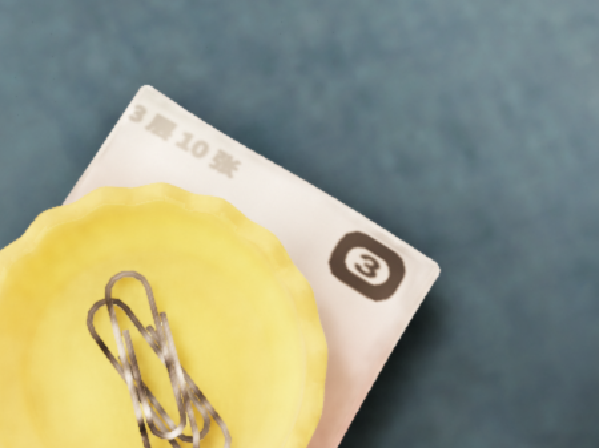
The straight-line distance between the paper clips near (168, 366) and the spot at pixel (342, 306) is 2.7 cm.
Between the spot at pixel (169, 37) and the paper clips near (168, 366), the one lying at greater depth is the spot at pixel (169, 37).
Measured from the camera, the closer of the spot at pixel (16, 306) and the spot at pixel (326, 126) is the spot at pixel (16, 306).
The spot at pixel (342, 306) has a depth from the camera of 17.0 cm.
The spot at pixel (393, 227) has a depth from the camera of 19.9 cm.
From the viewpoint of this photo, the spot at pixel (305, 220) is 17.2 cm away.
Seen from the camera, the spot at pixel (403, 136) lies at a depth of 20.3 cm.
